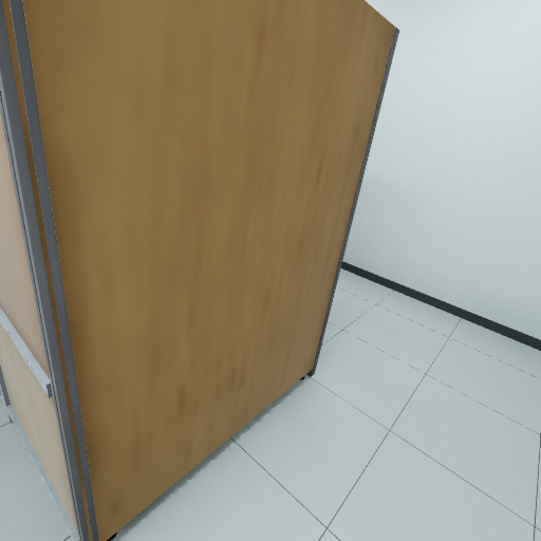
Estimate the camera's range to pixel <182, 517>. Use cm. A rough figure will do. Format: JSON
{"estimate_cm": 115}
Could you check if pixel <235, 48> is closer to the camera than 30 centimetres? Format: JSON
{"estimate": false}
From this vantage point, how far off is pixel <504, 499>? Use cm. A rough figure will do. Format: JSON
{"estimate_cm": 137}
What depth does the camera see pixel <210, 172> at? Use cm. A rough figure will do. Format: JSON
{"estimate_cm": 79}
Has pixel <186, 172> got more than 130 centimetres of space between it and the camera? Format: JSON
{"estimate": false}
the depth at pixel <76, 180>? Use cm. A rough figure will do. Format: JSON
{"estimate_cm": 58}
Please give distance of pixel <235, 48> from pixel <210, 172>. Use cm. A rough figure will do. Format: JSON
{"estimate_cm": 27}
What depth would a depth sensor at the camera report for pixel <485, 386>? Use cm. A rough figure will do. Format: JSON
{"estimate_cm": 202}
